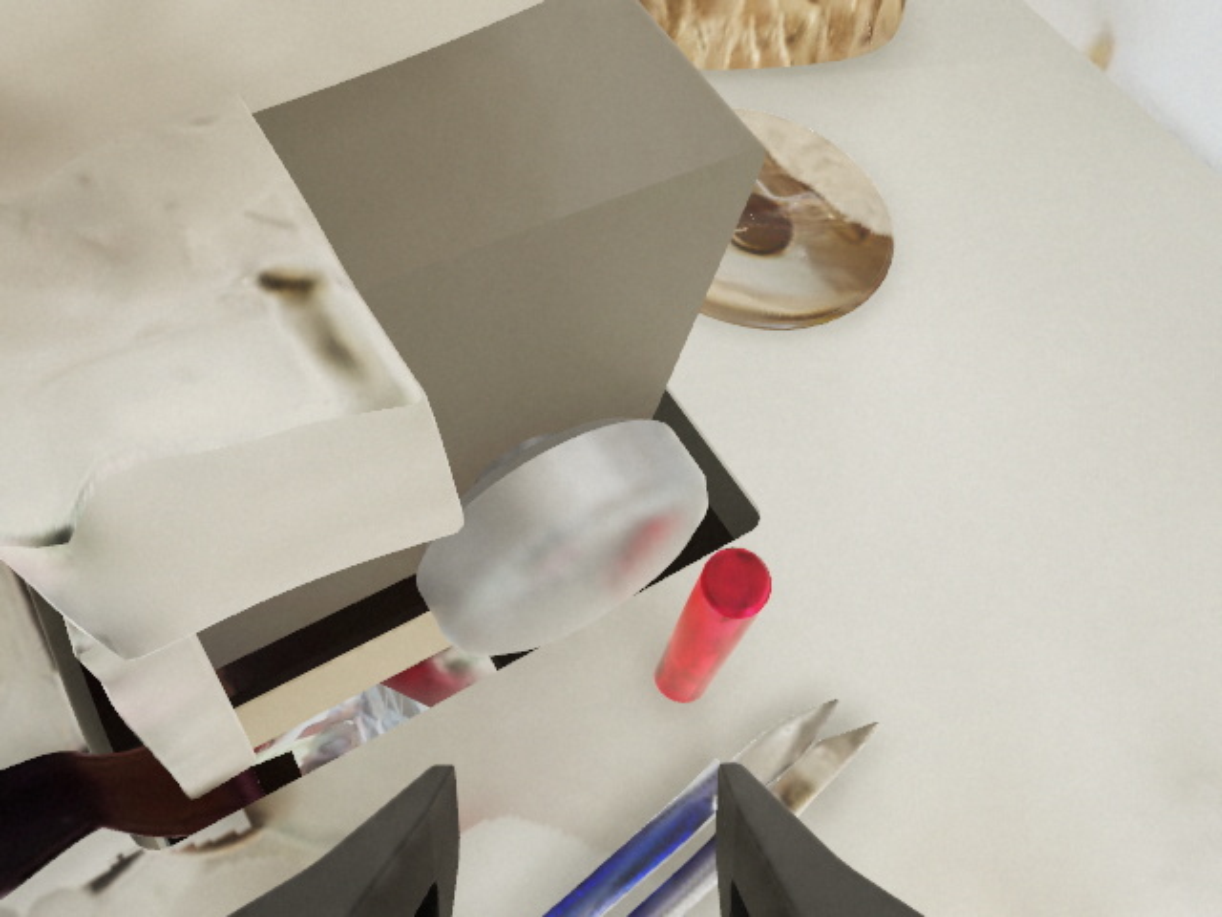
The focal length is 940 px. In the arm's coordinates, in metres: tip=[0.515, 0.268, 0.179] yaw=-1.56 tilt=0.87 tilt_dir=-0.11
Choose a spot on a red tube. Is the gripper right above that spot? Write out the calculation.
Red tube: pixel (707, 637)
Spot straight below the gripper: (535, 877)
Gap right in the image: about 0.028 m
Gap up in the image: about 0.038 m
Image right, in the arm's axes = (cos(yaw), sin(yaw)) = (cos(-1.56), sin(-1.56)) = (0.011, -1.000)
Image up, in the arm's axes = (-sin(yaw), cos(yaw)) = (1.000, 0.011)
Move = gap right * image right + gap up * image up = 0.028 * (0.011, -1.000) + 0.038 * (1.000, 0.011) = (0.038, -0.028) m
Target = tip + move = (0.515, 0.268) + (0.038, -0.028) = (0.553, 0.240) m
Length of the move = sqrt(0.038^2 + (-0.028)^2) = 0.047 m
Lined up (within 0.02 m)? 0.047 >= 0.02, so no
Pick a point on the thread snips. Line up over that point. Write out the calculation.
Thread snips: pixel (690, 810)
Spot straight below the gripper: (535, 877)
Gap right in the image: about 0.032 m
Gap up in the image: about 0.012 m
Image right, in the arm's axes = (cos(yaw), sin(yaw)) = (cos(-1.56), sin(-1.56)) = (0.011, -1.000)
Image up, in the arm's axes = (-sin(yaw), cos(yaw)) = (1.000, 0.011)
Move = gap right * image right + gap up * image up = 0.032 * (0.011, -1.000) + 0.012 * (1.000, 0.011) = (0.012, -0.032) m
Target = tip + move = (0.515, 0.268) + (0.012, -0.032) = (0.527, 0.236) m
Length of the move = sqrt(0.012^2 + (-0.032)^2) = 0.034 m
Already lined up (within 0.02 m)? 0.034 >= 0.02, so no
